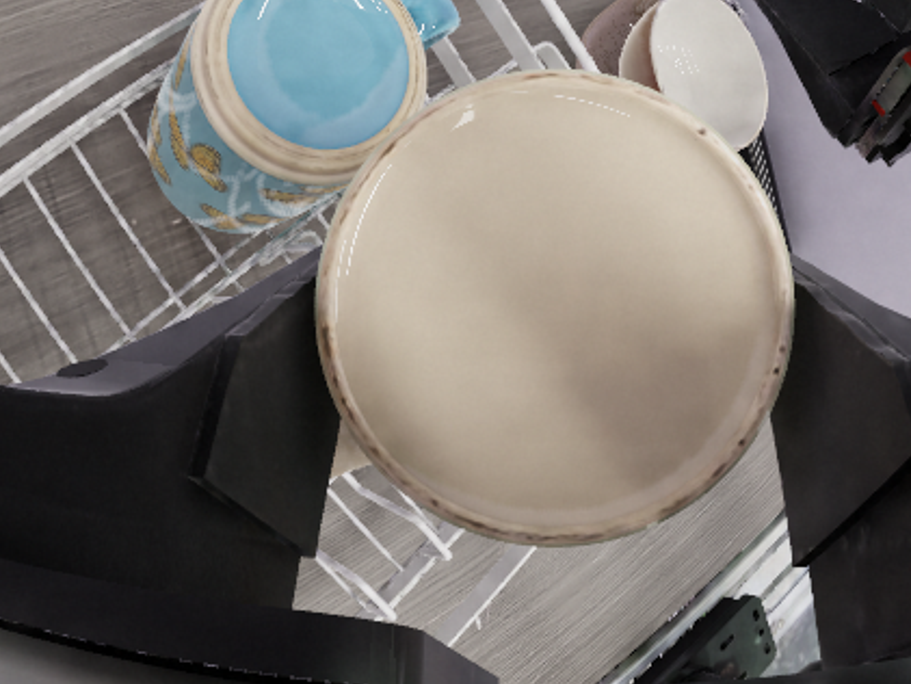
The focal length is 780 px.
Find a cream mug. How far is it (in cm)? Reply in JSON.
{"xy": [565, 386], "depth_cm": 11.5}
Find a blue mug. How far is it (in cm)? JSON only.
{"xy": [306, 50], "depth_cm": 24.4}
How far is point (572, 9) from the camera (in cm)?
52.7
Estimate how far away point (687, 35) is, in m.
0.551
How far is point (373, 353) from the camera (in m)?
0.116
